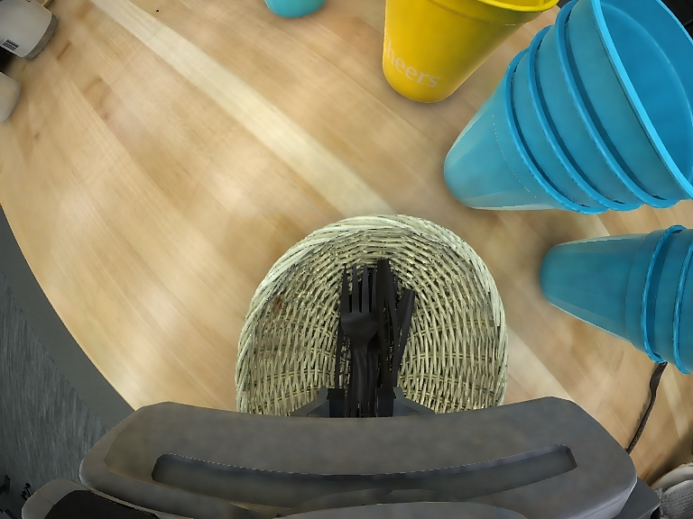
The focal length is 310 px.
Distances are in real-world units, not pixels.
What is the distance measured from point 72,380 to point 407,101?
6.803 feet

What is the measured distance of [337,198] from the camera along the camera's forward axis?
211 mm

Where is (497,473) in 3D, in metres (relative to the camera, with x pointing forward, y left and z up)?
(0.077, -0.049, -0.070)

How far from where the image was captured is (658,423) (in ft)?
0.749

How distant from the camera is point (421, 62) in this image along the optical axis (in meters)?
0.149

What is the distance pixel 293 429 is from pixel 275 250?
13.1 cm

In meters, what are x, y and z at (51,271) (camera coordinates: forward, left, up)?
(0.212, 0.293, -0.012)

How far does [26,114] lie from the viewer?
0.201 meters

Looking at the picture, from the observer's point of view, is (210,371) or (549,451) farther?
(210,371)

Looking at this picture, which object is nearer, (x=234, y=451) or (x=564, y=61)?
(x=564, y=61)

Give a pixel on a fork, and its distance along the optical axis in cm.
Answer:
(358, 321), 19.7 cm

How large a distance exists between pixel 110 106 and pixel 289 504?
1.050 feet

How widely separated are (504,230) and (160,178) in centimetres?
26.8

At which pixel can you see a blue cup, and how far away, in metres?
(659, 326), 0.090 metres

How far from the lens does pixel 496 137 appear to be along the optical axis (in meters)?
0.113

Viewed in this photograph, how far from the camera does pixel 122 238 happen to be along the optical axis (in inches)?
8.30

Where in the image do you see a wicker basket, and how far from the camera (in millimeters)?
(363,225), 154 millimeters

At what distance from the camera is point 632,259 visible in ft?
0.379

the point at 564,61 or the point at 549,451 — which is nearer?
the point at 564,61

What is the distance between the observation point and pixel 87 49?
0.198 meters
